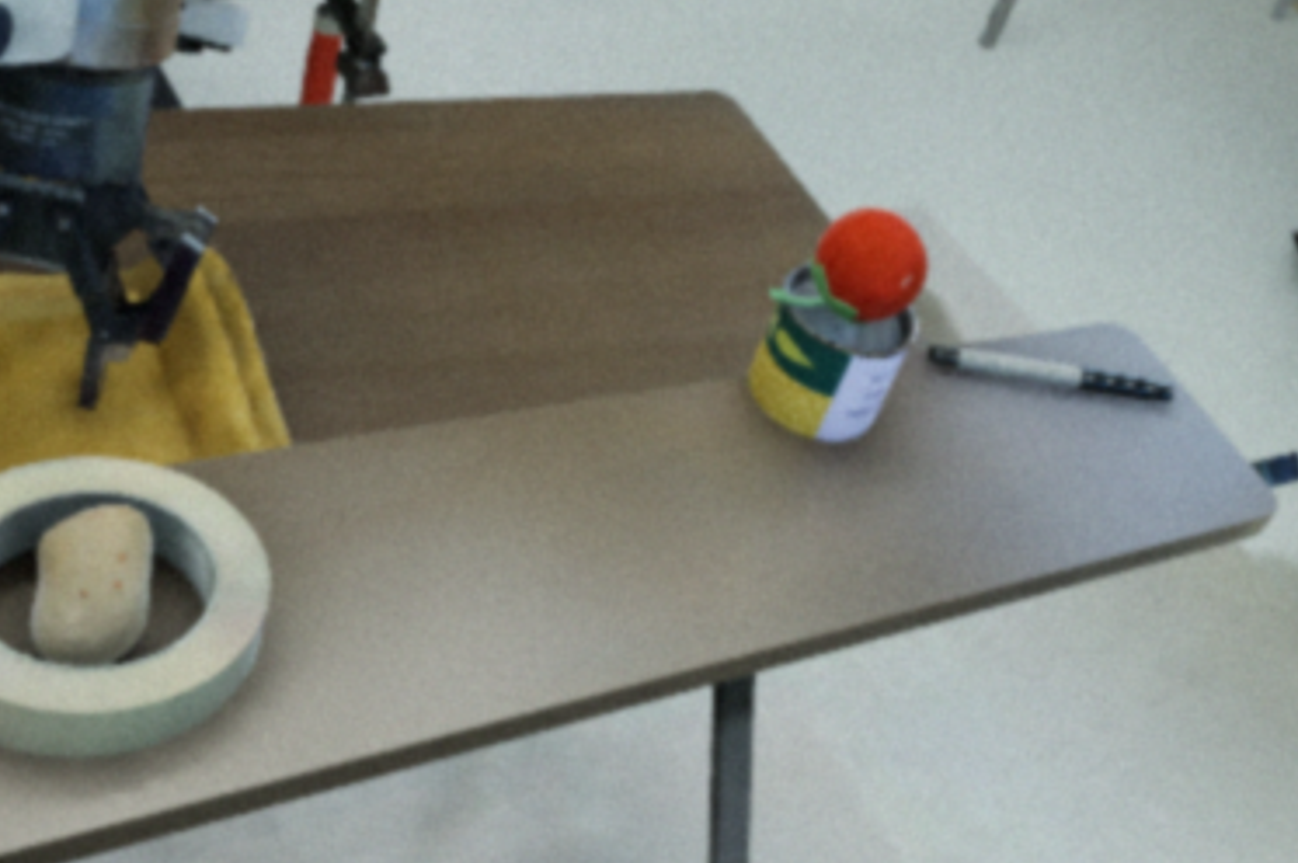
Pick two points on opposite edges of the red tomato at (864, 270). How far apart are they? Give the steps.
Actual size ≈ 5.3 cm
Edges: (829, 309), (910, 222)
Size in the image = √((910 - 829)² + (309 - 222)²) = 119 px
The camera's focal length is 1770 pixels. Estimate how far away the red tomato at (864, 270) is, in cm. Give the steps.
Distance from the camera = focal length × actual size / size in the image = 1770 × 5.3 / 119 = 78.8 cm
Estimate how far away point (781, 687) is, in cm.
181.5
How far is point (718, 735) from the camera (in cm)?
136.0
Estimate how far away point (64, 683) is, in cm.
56.6
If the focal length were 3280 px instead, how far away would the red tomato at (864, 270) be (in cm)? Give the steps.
Distance from the camera = focal length × actual size / size in the image = 3280 × 5.3 / 119 = 146.1 cm
